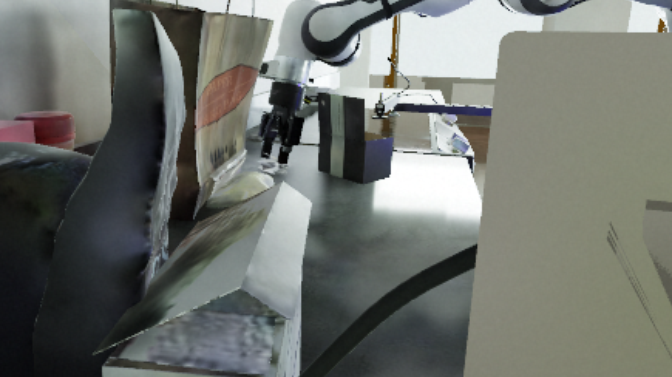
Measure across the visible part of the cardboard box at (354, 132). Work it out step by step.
Actual span ≈ 16.7 cm
Edges: (354, 97), (356, 181)
Span in pixels = √((356 - 354)² + (181 - 97)²) = 84 px
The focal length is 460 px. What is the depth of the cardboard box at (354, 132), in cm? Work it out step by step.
Distance = focal length × actual span / span in pixels = 460 × 16.7 / 84 = 91.5 cm
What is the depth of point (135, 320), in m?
0.194
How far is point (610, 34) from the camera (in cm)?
6.2
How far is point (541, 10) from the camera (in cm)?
81.6
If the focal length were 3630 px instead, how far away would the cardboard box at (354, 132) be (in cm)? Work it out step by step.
Distance = focal length × actual span / span in pixels = 3630 × 16.7 / 84 = 721.7 cm
